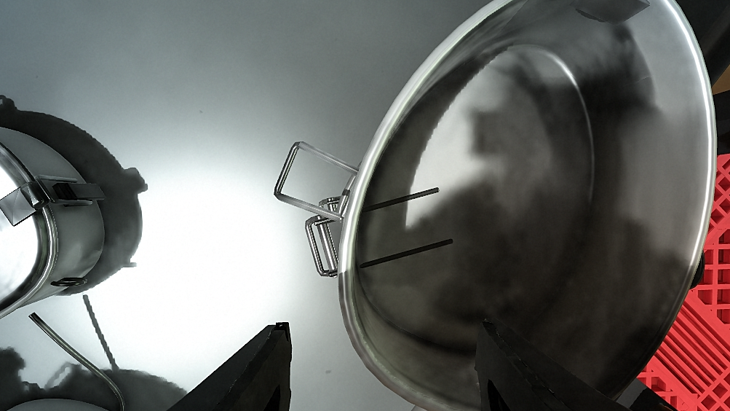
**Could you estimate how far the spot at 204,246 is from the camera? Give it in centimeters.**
~32.8 cm

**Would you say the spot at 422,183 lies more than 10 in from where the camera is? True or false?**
False

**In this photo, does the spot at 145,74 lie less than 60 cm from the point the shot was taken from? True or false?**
True

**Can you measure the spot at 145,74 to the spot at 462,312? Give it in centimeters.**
~30.9 cm

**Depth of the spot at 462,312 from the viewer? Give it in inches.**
~7.6 in

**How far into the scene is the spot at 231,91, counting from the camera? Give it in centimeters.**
~32.4 cm

